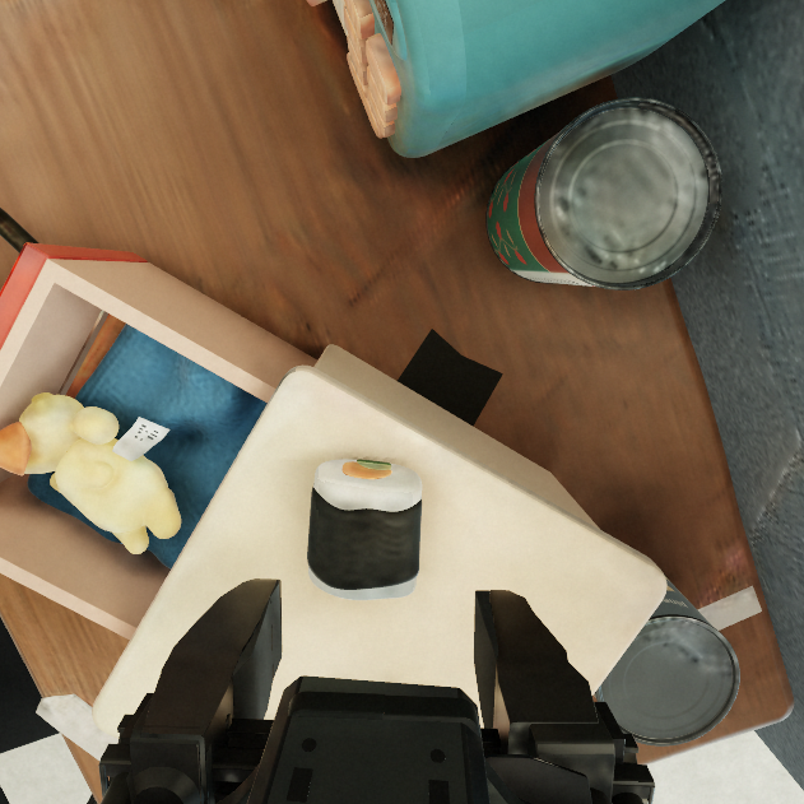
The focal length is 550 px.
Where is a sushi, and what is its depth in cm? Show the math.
Position in the image: (344, 497)
Endpoints: (361, 600), (367, 460)
Span in the image = √((367 − 361)² + (600 − 460)²) = 140 px
Actual span ≈ 3.9 cm
Distance = focal length × actual span / span in the image = 550 × 3.9 / 140 = 15.3 cm
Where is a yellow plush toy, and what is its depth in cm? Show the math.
Position in the image: (129, 495)
Endpoints: (24, 411), (178, 509)
Span in the image = √((178 − 24)² + (509 − 411)²) = 183 px
Actual span ≈ 6.7 cm
Distance = focal length × actual span / span in the image = 550 × 6.7 / 183 = 20.1 cm
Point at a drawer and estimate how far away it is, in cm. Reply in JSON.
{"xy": [40, 548], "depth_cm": 21.1}
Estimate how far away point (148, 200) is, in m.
0.261
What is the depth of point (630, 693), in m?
0.244
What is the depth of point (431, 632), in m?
0.185
